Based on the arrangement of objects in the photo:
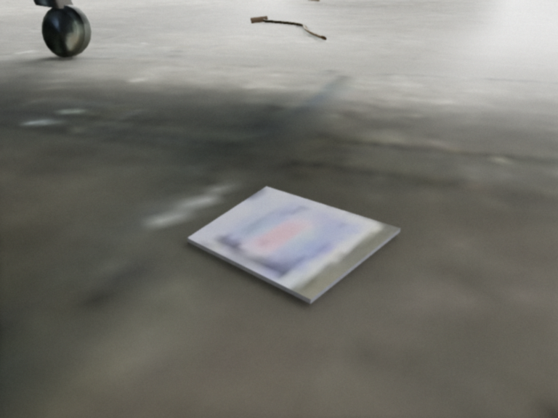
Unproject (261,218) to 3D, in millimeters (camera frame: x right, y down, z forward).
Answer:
(-6, 3, 153)

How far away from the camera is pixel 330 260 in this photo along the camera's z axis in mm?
130

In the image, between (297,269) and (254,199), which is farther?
(254,199)

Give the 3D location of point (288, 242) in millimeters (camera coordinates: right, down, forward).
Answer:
(3, 11, 139)

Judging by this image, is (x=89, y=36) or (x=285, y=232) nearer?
(x=285, y=232)

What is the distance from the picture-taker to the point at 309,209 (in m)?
0.159

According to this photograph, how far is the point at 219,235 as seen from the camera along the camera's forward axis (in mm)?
143

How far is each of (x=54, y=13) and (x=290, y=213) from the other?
1.409ft

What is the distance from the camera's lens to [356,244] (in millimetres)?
138

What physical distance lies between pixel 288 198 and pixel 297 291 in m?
0.056

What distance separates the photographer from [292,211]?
0.158 m

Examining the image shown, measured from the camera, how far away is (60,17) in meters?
0.452

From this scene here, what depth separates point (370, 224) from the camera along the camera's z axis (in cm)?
14.9

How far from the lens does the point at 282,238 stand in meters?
0.142

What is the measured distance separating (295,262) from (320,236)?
0.054 ft
